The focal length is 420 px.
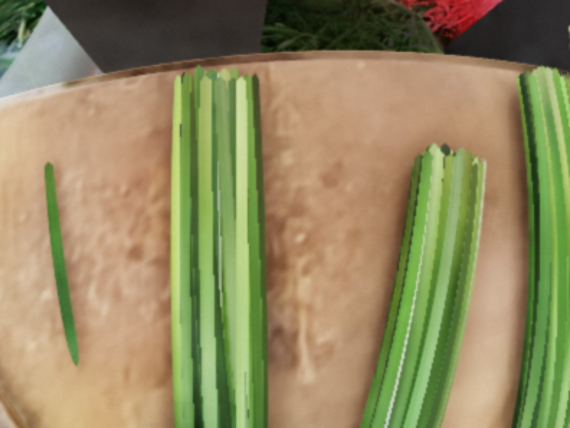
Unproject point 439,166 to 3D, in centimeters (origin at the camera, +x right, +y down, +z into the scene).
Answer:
(6.2, -2.0, 15.9)

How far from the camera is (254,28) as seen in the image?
0.992 feet

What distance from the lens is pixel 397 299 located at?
0.164 metres

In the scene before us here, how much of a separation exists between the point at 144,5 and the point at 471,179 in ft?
0.729

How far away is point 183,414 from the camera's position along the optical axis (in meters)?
0.144

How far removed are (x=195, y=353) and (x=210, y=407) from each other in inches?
0.84

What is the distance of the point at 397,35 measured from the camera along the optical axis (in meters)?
0.607

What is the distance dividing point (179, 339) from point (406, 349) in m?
0.089

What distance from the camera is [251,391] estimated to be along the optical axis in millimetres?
149

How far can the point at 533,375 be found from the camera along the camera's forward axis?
0.168 metres

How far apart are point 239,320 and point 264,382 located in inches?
1.19

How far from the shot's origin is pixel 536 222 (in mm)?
175

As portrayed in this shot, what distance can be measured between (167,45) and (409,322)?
10.79 inches

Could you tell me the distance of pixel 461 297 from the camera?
0.155m

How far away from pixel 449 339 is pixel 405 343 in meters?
0.019

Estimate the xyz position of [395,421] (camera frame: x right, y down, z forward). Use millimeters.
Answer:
(47, 83, 151)

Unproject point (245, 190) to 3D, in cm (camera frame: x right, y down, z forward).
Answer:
(-1.4, -0.8, 14.9)

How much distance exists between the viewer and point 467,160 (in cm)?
15.8
